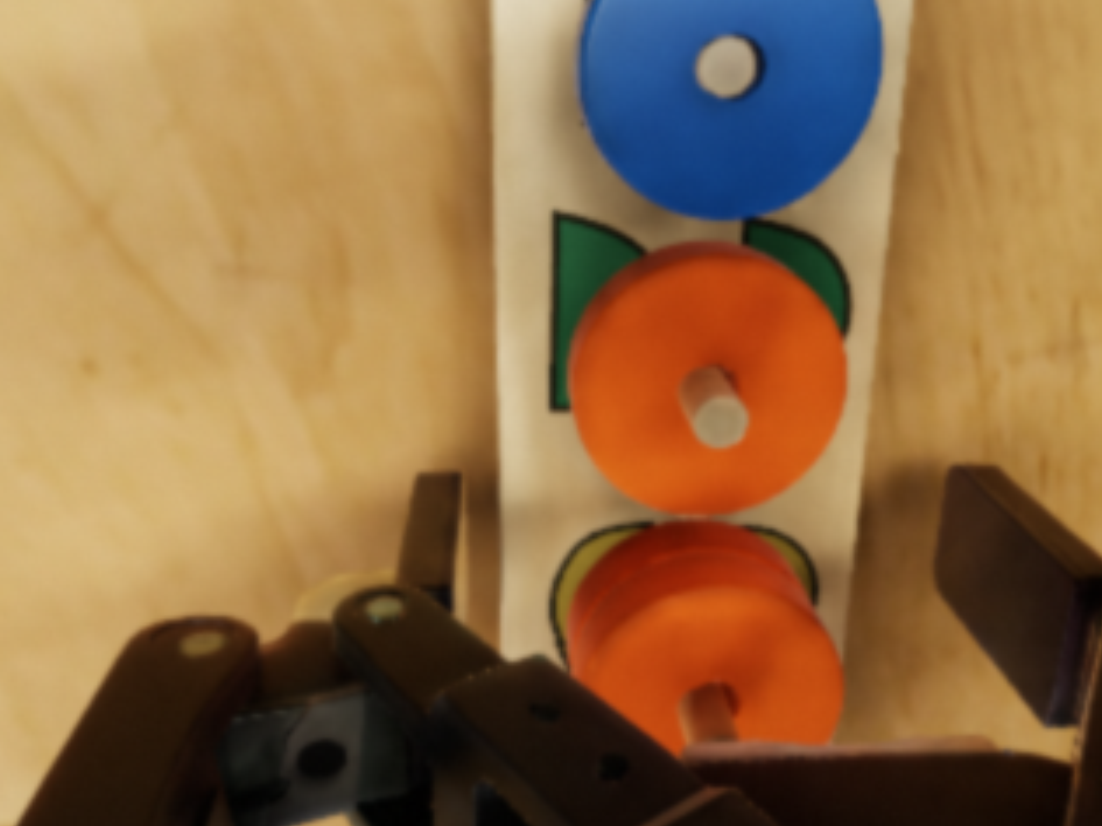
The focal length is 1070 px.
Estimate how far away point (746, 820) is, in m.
0.08
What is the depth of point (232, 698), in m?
0.10
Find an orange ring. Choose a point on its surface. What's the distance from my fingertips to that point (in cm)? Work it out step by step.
Where the fingertips would meet: pixel (690, 499), depth ~ 17.3 cm
Orange ring: pixel (806, 397), depth ~ 14.1 cm
Ahead = object depth - fingertip depth = 14.1 - 17.3 = -3.2 cm
Right of the fingertips ~ 1.1 cm
Down from the fingertips ~ -1.7 cm
Distance = sqrt(ahead**2 + right**2 + down**2) = sqrt((-3.2)**2 + 1.1**2 + (-1.7)**2) = 3.8 cm
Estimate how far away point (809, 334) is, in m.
0.14
